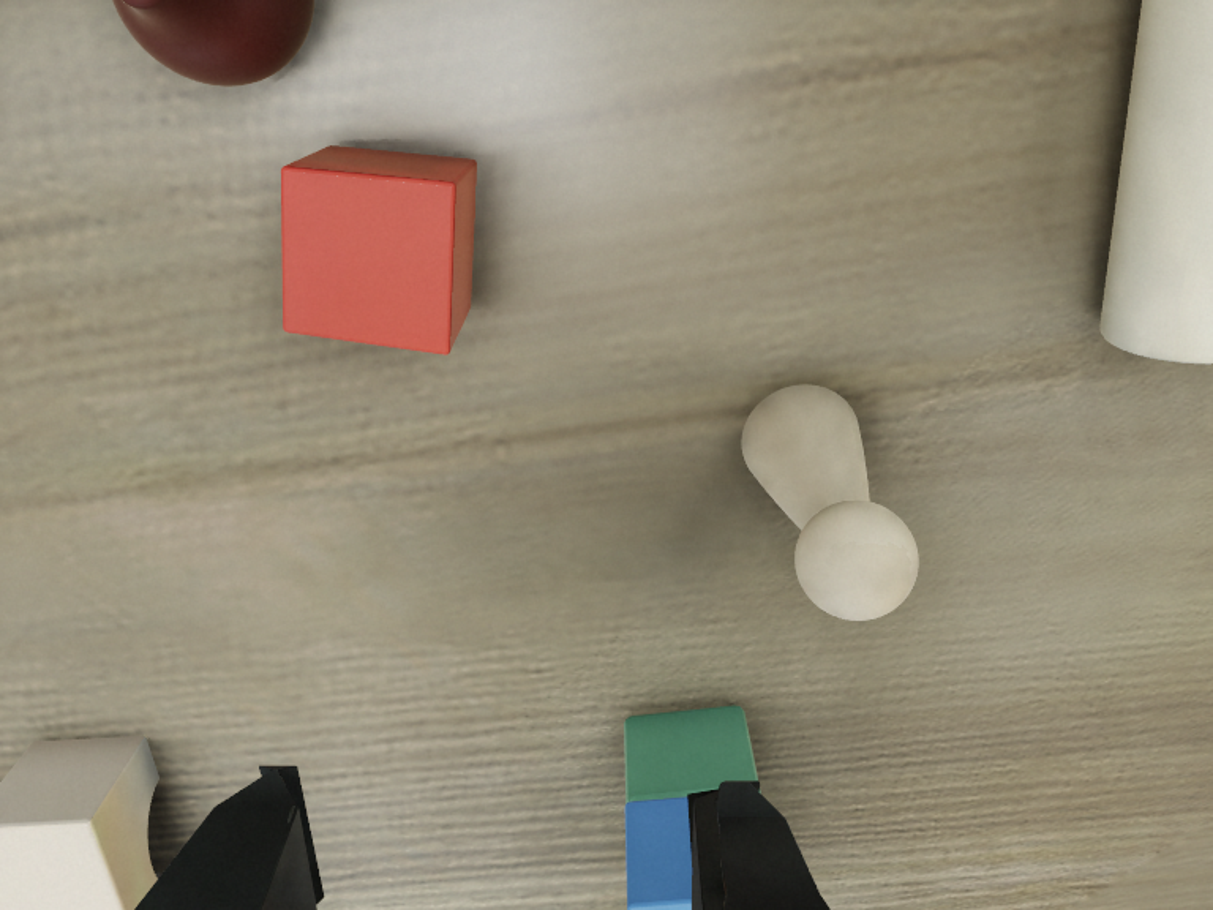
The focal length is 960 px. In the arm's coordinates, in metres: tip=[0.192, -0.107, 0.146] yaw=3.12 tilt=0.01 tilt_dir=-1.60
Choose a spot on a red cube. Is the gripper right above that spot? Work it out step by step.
Red cube: at (381, 245)
Going straight down, the gripper lands at: (544, 522)
Error right in the picture ≈ -0.022 m
Error up in the picture ≈ 0.069 m
Picture right, in the arm's axes = (cos(yaw), sin(yaw)) = (cos(3.12), sin(3.12)) = (-1.000, 0.022)
Picture up, in the arm's axes = (-sin(yaw), cos(yaw)) = (-0.022, -1.000)
Move = error right × picture right + error up × picture up = -0.022 × (-1.000, 0.022) + 0.069 × (-0.022, -1.000) = (0.020, -0.069) m
Goal = tip + move = (0.192, -0.107) + (0.020, -0.069) = (0.212, -0.176) m
Distance to move = √(0.020² + (-0.069)²) = 0.072 m
Lined up (within 0.02 m)? 0.072 ≥ 0.02, so no
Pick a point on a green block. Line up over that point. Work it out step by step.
Green block: at (700, 763)
Going straight down, the gripper lands at: (544, 522)
Error right in the picture ≈ 0.036 m
Error up in the picture ≈ -0.051 m
Picture right, in the arm's axes = (cos(yaw), sin(yaw)) = (cos(3.12), sin(3.12)) = (-1.000, 0.022)
Picture up, in the arm's axes = (-sin(yaw), cos(yaw)) = (-0.022, -1.000)
Move = error right × picture right + error up × picture up = 0.036 × (-1.000, 0.022) + (-0.051) × (-0.022, -1.000) = (-0.035, 0.052) m
Goal = tip + move = (0.192, -0.107) + (-0.035, 0.052) = (0.157, -0.055) m
Distance to move = √((-0.035)² + 0.052²) = 0.063 m
Lined up before moving (within 0.02 m)? 0.063 ≥ 0.02, so no
